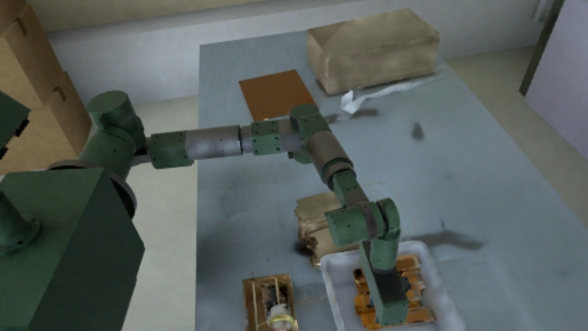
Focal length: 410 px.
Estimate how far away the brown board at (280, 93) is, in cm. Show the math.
Physical size ~ 23.8 cm
Opposite edges: (246, 101), (307, 88)
Size in pixels = sqrt((307 - 246)**2 + (101 - 88)**2) = 62 px
Depth = focal length * physical size / size in pixels = 410 * 23.8 / 62 = 157.4 cm
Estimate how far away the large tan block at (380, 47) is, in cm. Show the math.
Physical size ~ 48.1 cm
Opposite edges: (309, 63), (440, 35)
Size in pixels = sqrt((440 - 309)**2 + (63 - 35)**2) = 134 px
Depth = focal length * physical size / size in pixels = 410 * 48.1 / 134 = 147.2 cm
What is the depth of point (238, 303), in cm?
94.9
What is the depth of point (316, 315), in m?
0.909
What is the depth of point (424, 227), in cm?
105.0
